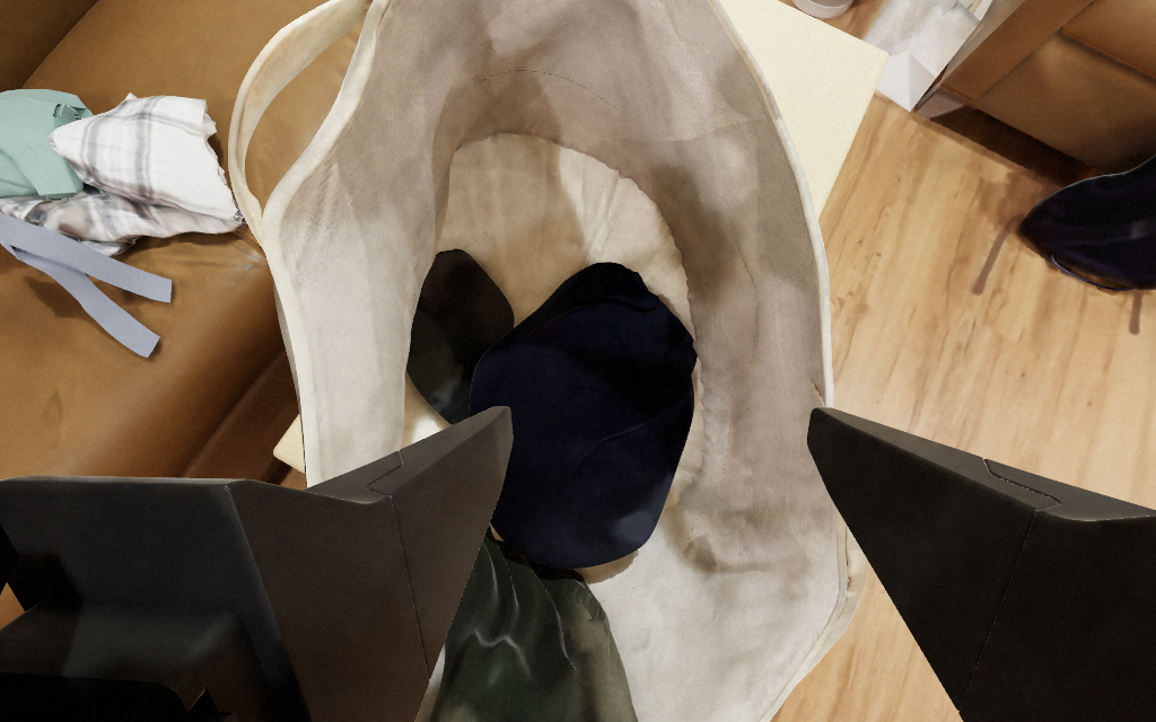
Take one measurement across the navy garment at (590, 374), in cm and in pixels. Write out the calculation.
Physical span ≈ 33.1 cm
Edges: (528, 558), (627, 268)
Apparent span = sqrt((627 - 528)^2 + (558 - 268)^2) = 306 px
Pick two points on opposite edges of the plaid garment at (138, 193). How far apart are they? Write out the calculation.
Physical span ≈ 27.6 cm
Edges: (65, 289), (206, 106)
Apparent span = sqrt((206 - 65)^2 + (289 - 106)^2) = 231 px
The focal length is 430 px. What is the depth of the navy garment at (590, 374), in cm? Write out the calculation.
Distance from the camera = focal length * physical span / apparent span = 430 * 33.1 / 306 = 46.5 cm
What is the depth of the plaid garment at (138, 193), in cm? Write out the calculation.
Distance from the camera = focal length * physical span / apparent span = 430 * 27.6 / 231 = 51.4 cm
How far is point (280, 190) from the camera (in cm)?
17.6
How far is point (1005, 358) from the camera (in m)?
1.122
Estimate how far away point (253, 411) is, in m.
0.718
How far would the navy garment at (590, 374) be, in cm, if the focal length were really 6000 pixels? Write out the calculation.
Distance from the camera = focal length * physical span / apparent span = 6000 * 33.1 / 306 = 649.0 cm
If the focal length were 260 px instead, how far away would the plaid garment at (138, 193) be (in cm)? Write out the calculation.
Distance from the camera = focal length * physical span / apparent span = 260 * 27.6 / 231 = 31.1 cm
